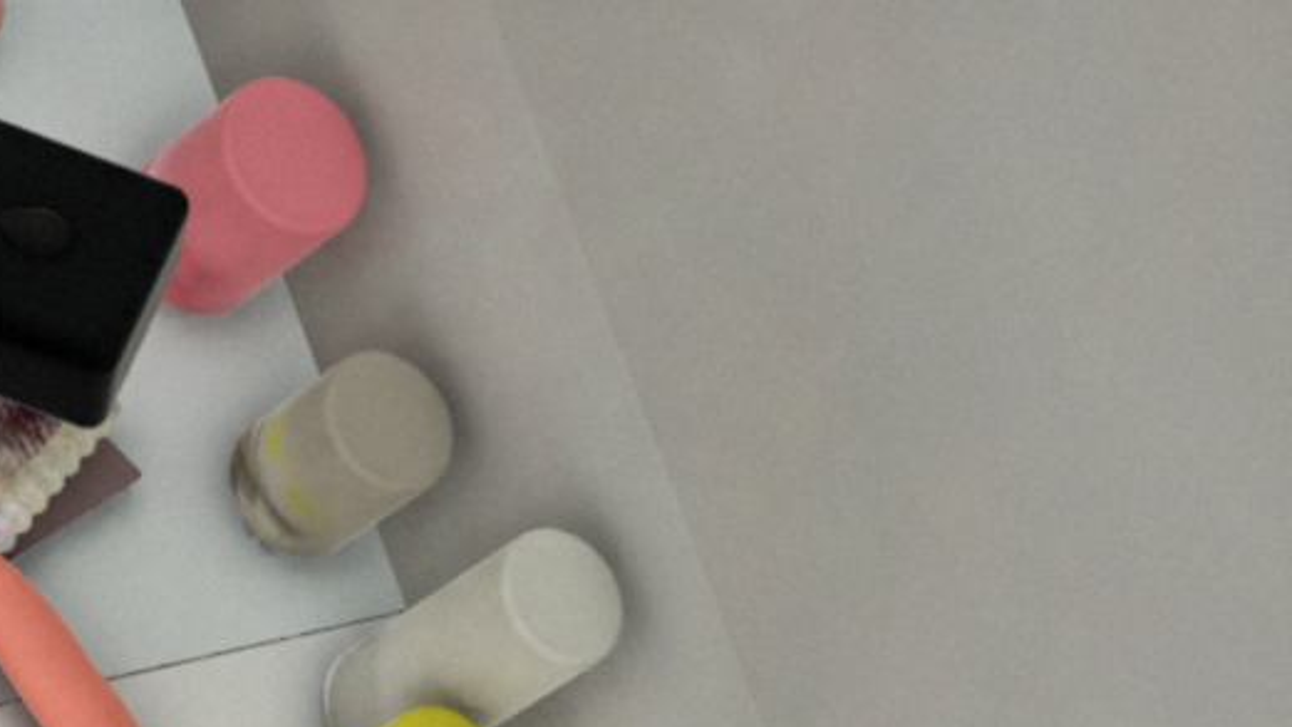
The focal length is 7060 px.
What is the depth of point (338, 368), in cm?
145.6
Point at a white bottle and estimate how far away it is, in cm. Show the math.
Location: (492, 656)
Edges: (434, 593), (513, 717)
Span in pixels = sqrt((513 - 434)^2 + (717 - 593)^2) = 147 px
Real span ≈ 3.0 cm
Distance from the camera = focal length * real span / span in pixels = 7060 * 3.0 / 147 = 144.1 cm
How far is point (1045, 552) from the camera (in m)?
1.34
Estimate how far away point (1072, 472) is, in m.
1.33
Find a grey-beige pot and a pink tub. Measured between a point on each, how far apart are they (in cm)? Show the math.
Grey-beige pot: pixel (338, 420), depth ≈ 145.0 cm
Pink tub: pixel (271, 147), depth ≈ 145.9 cm
Gap across the image ≈ 5.8 cm
Depth gap = 145.9 - 145.0 = 0.9 cm
Distance = sqrt(gap across the image^2 + depth gap^2) = sqrt(5.8^2 + 0.9^2) = 5.9 cm
